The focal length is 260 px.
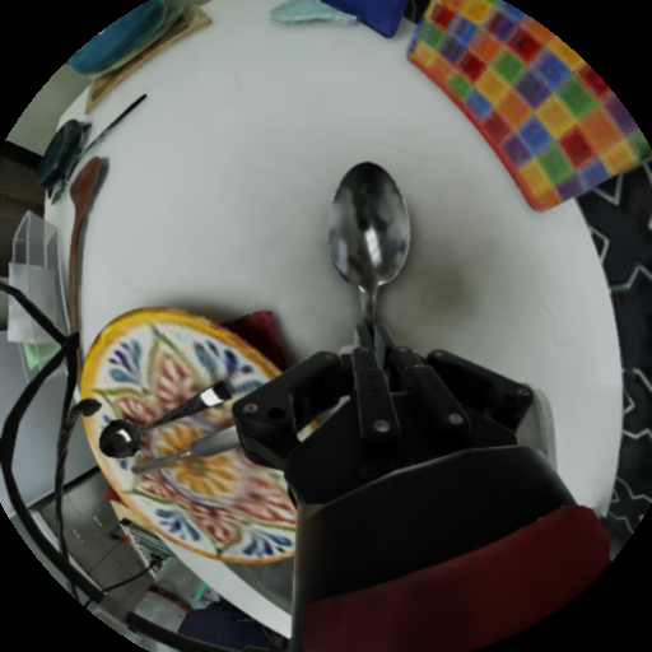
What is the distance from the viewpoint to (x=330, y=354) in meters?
0.122

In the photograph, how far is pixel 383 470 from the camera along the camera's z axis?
6.3 cm

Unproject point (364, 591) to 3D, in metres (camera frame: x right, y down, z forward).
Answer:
(0.005, 0.037, 0.022)

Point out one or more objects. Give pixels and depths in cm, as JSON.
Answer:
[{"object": "silver spoon", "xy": [373, 237], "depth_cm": 16.5}, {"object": "silver cutlery handle", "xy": [204, 445], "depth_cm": 16.8}, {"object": "brown wooden spoon", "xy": [82, 201], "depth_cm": 19.2}]

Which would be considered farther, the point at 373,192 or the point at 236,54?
the point at 236,54

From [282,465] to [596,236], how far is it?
347 millimetres

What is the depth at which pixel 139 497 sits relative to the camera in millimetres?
186

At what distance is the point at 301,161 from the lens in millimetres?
180

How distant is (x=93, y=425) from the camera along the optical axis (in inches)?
6.97

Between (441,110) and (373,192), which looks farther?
(441,110)

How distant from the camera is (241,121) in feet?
0.597

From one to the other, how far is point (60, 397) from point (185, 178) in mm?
1322

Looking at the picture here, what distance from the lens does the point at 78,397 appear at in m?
0.214

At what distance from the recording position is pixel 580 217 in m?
0.158

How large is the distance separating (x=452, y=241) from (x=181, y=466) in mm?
301

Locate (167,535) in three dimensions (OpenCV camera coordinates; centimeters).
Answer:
(-18.0, 23.8, 18.0)

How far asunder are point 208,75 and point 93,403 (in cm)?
36.1
